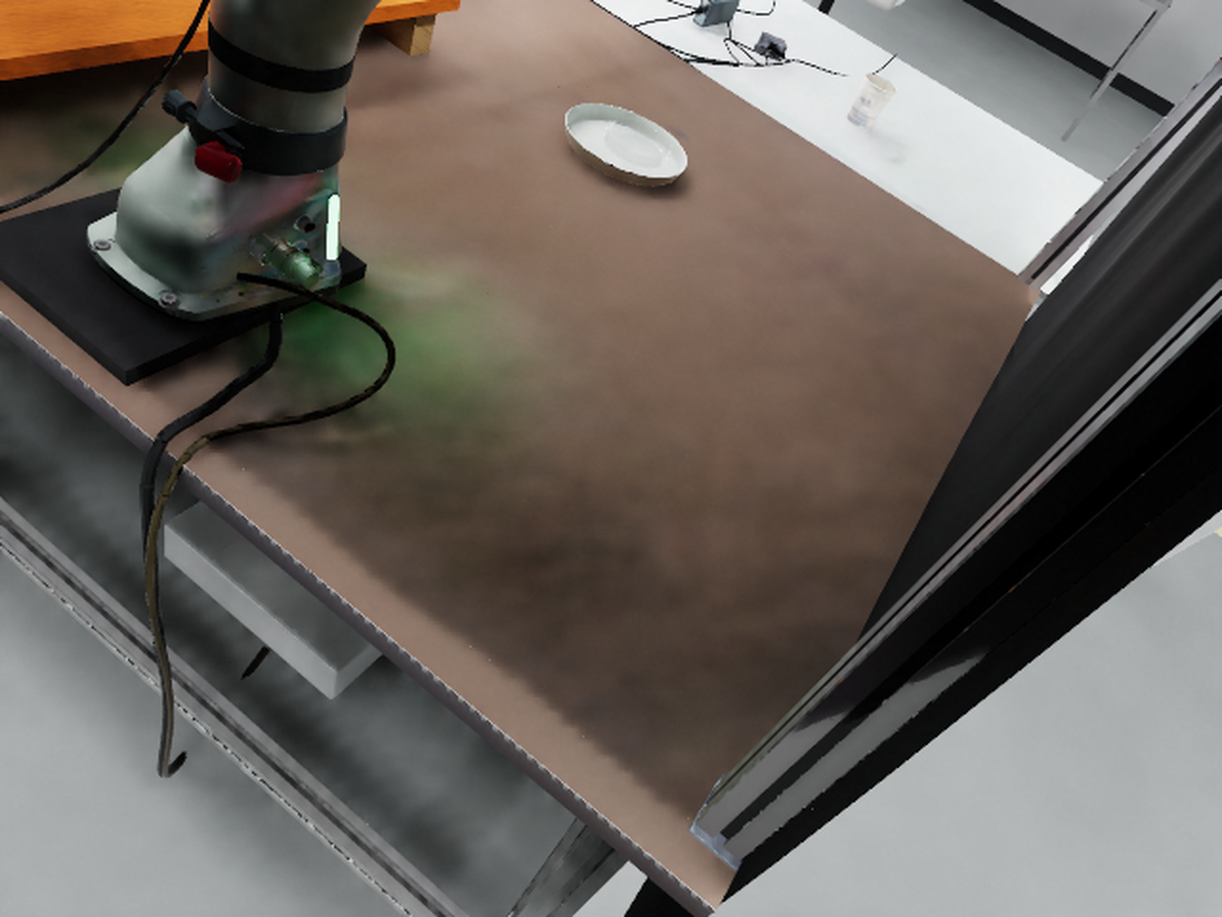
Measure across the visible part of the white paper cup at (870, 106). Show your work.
Physical size ≈ 10.0 cm
Opposite edges: (861, 127), (883, 78)
Size in pixels = √((883 − 861)² + (127 − 78)²) = 54 px
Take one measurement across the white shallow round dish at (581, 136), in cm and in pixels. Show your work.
Physical size ≈ 18.2 cm
Opposite edges: (565, 116), (680, 173)
Size in pixels = √((680 − 565)² + (173 − 116)²) = 128 px
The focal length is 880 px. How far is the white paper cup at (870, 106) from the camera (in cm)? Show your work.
Depth = focal length × physical size ÷ size in pixels = 880 × 10.0 ÷ 54 = 163.0 cm
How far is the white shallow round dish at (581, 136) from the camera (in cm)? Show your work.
Depth = focal length × physical size ÷ size in pixels = 880 × 18.2 ÷ 128 = 125.1 cm
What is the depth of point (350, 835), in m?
1.102
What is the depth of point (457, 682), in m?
0.634
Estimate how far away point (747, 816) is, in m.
0.585
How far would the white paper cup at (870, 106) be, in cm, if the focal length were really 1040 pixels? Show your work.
Depth = focal length × physical size ÷ size in pixels = 1040 × 10.0 ÷ 54 = 192.6 cm
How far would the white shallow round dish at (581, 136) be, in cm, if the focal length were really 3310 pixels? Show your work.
Depth = focal length × physical size ÷ size in pixels = 3310 × 18.2 ÷ 128 = 470.6 cm
